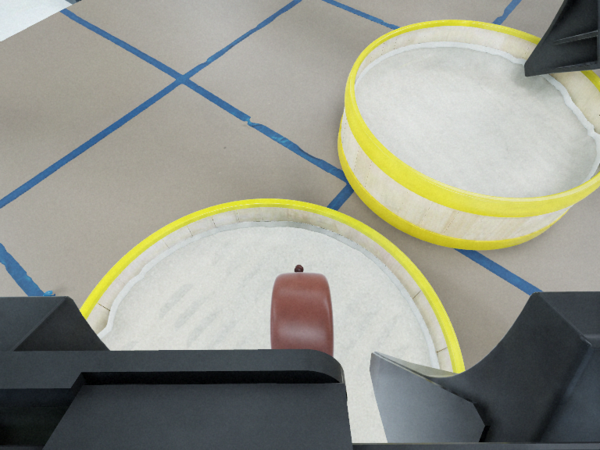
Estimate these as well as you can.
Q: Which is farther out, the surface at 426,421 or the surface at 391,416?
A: The surface at 391,416
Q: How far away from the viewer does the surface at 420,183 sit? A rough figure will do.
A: Approx. 24cm
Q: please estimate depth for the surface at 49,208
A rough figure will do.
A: Approx. 31cm
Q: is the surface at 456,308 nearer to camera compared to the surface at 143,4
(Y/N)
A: Y
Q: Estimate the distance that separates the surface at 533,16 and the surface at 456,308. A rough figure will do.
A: Approx. 43cm
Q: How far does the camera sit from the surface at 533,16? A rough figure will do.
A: Approx. 45cm
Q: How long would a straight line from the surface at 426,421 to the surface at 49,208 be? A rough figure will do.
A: Approx. 35cm
